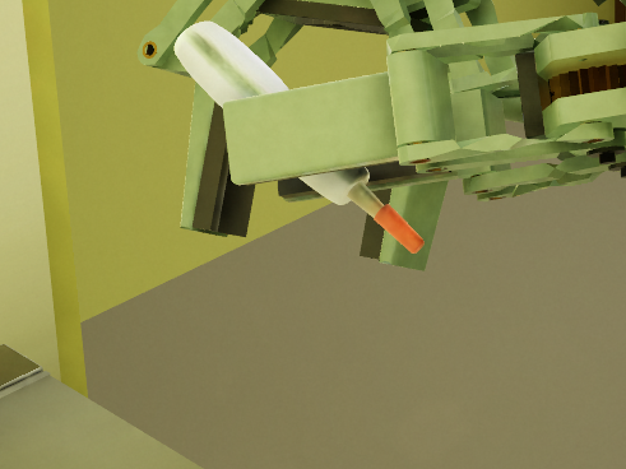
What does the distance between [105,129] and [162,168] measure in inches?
3.51

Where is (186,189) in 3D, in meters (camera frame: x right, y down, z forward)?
(-0.042, -0.015, 0.931)

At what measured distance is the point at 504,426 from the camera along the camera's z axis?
242.7 cm

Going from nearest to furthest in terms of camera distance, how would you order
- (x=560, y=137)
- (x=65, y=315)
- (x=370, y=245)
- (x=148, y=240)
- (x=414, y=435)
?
(x=560, y=137)
(x=370, y=245)
(x=65, y=315)
(x=414, y=435)
(x=148, y=240)

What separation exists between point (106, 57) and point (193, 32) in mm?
1750

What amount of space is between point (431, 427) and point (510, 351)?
5.59 inches

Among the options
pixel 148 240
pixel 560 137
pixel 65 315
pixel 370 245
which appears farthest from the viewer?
pixel 148 240

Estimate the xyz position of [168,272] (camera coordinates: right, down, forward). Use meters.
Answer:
(-0.137, 0.036, 2.669)

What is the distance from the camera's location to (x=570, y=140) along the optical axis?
2.366 ft

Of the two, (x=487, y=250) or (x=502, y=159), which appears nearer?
(x=502, y=159)

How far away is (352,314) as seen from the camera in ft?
8.54

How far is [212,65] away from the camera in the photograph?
774 millimetres

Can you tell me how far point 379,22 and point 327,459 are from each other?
152.0cm

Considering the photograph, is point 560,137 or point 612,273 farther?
point 612,273

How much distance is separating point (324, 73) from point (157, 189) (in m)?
0.22

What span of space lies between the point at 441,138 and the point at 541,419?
5.651ft

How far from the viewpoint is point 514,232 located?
2.72 metres

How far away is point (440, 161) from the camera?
0.73m

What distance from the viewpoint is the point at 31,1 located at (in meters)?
1.07

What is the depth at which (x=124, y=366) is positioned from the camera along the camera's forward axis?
254.1cm

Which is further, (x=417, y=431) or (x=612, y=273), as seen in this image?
(x=612, y=273)

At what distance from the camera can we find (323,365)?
2527 mm

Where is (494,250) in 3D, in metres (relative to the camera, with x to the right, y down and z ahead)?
(0.174, 0.015, 2.694)
